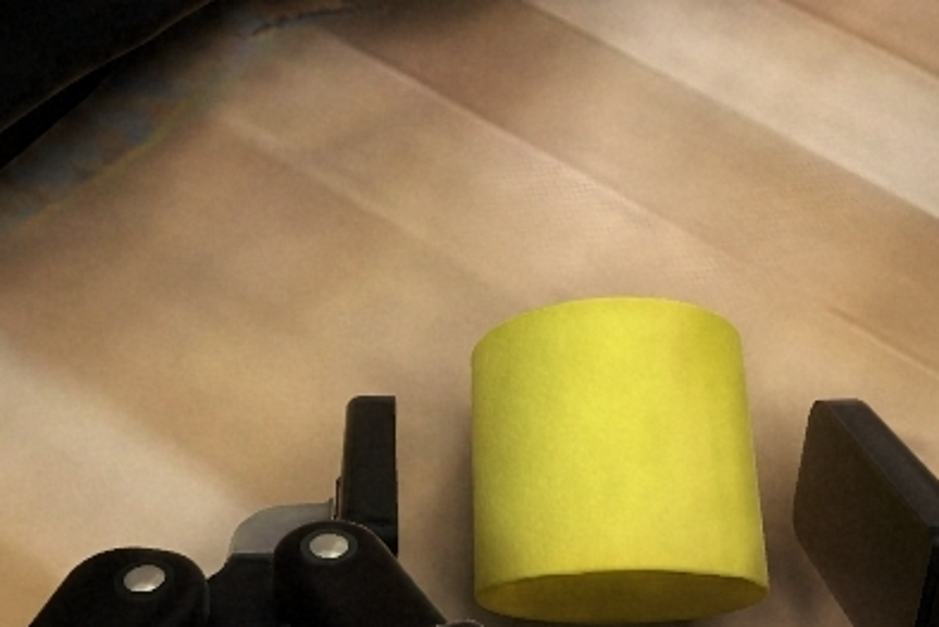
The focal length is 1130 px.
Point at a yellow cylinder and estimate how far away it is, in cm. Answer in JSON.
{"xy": [587, 385], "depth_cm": 14.1}
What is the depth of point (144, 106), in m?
0.202
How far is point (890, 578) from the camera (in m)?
0.133
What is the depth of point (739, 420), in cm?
14.6
